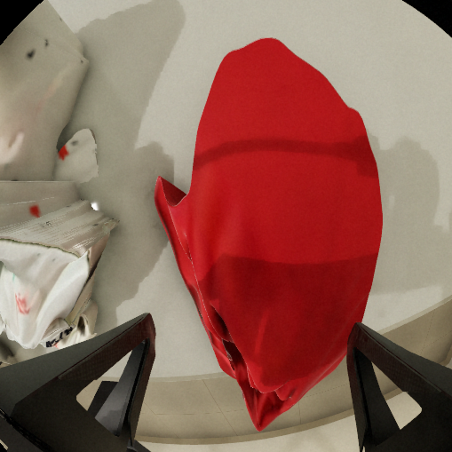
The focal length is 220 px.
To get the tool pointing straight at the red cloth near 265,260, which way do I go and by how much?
6 millimetres to the right and 34 millimetres up.
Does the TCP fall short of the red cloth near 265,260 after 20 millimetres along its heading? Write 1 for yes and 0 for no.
0
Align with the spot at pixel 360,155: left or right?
Right.
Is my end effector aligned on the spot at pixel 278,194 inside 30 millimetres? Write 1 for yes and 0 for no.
0
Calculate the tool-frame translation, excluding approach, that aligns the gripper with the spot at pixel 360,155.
49 millimetres to the right and 78 millimetres up.
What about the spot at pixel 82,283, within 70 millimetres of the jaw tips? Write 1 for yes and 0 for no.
0
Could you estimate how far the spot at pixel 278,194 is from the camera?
Approximately 85 millimetres.
